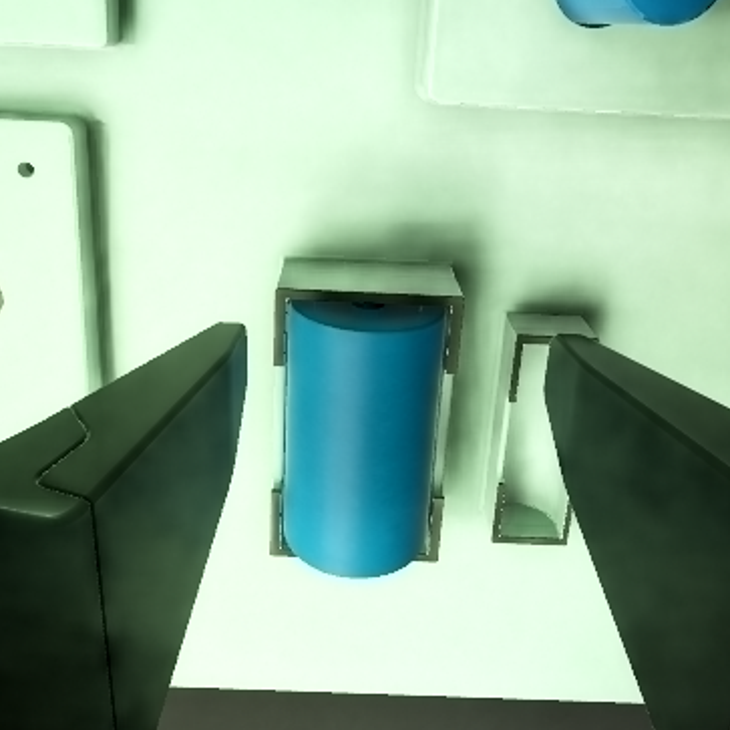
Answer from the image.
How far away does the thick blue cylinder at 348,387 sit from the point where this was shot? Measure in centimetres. 14.7 centimetres
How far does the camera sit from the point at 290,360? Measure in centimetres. 15.6 centimetres
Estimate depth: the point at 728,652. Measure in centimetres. 7.0 centimetres
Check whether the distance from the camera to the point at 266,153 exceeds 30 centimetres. No
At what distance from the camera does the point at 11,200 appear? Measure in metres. 0.154 metres
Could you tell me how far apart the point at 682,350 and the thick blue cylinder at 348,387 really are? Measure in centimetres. 8.7 centimetres
